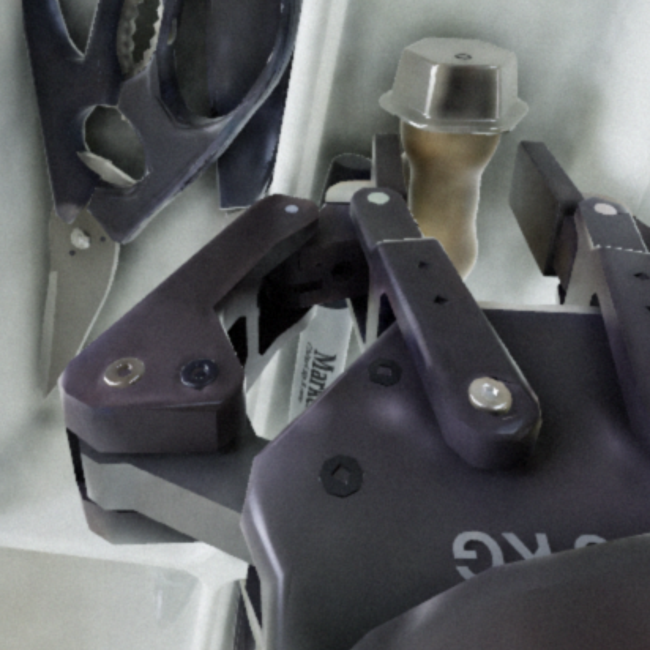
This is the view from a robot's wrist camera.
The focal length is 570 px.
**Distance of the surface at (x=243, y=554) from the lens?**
Depth: 3.4 inches.

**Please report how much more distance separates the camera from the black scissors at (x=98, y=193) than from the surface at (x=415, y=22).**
Just about 1.0 inches.

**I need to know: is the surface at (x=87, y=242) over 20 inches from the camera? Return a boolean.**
false

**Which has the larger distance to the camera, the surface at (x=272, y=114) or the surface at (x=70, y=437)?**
Farther: the surface at (x=272, y=114)

